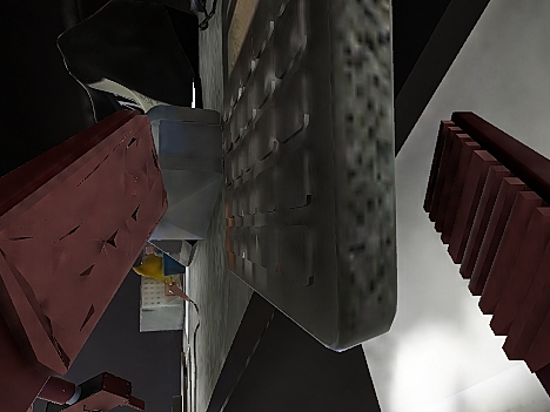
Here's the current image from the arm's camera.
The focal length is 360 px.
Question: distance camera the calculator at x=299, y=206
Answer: 3 inches

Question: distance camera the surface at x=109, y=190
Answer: 2 inches

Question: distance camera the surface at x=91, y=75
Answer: 24 inches

